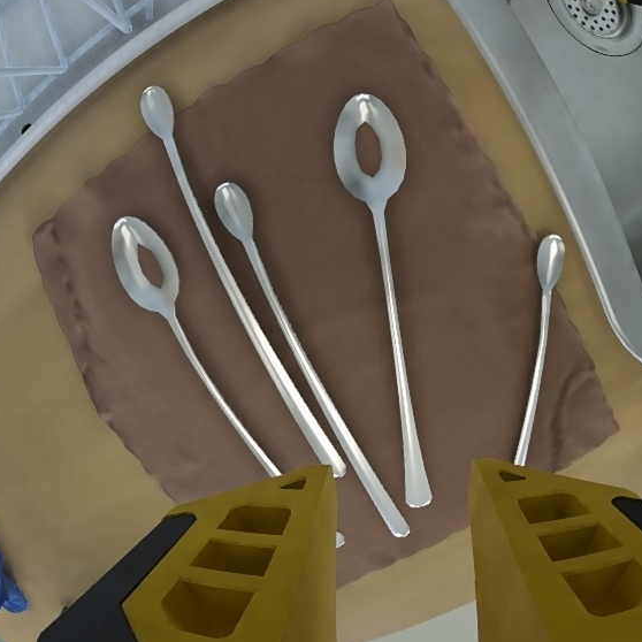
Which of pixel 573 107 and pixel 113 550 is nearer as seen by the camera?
pixel 113 550

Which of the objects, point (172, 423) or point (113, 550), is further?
point (113, 550)

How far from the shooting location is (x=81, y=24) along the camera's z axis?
145 mm

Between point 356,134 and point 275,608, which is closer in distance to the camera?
point 275,608

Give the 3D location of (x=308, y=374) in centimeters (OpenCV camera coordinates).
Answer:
(-0.5, 2.3, 17.9)

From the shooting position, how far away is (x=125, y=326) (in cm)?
18.5

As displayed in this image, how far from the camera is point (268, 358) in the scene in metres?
0.180

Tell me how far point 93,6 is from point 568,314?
228 millimetres

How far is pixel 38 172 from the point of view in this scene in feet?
0.553

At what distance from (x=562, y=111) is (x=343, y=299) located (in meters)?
0.128

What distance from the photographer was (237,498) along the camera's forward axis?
2.85 inches

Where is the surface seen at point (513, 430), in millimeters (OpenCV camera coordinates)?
(92, 56, 189)

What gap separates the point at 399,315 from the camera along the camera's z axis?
0.577 ft

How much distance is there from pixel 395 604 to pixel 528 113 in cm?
28.8

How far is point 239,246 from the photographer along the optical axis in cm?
17.2

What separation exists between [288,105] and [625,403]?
0.736 feet

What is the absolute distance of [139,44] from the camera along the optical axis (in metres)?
0.131
